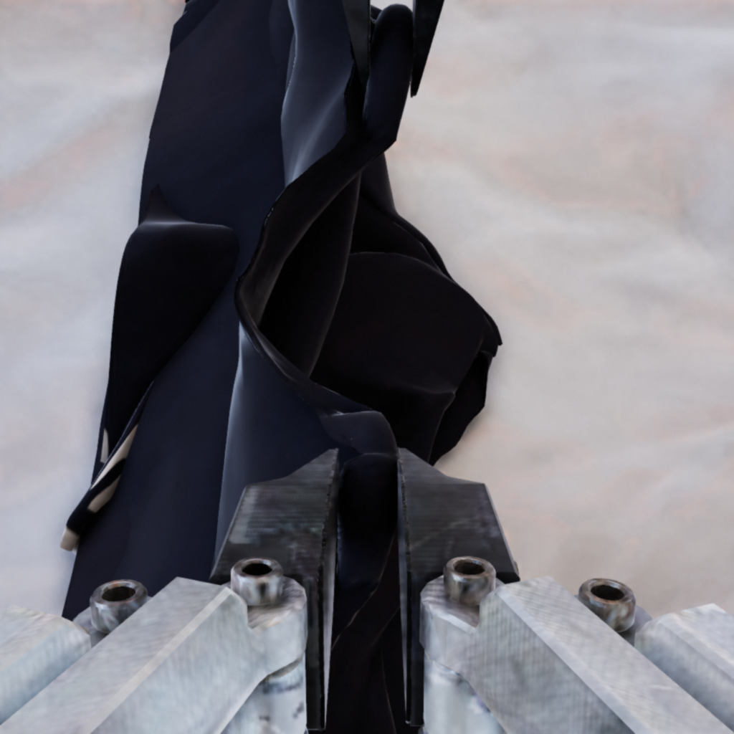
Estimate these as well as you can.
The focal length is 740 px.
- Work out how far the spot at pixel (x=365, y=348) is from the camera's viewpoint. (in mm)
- 290 mm
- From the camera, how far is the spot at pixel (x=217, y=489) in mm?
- 216 mm
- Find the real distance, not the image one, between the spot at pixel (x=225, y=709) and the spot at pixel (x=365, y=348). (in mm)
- 229 mm
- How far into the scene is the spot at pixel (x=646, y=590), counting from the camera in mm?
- 319 mm
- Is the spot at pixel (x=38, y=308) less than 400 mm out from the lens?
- Yes
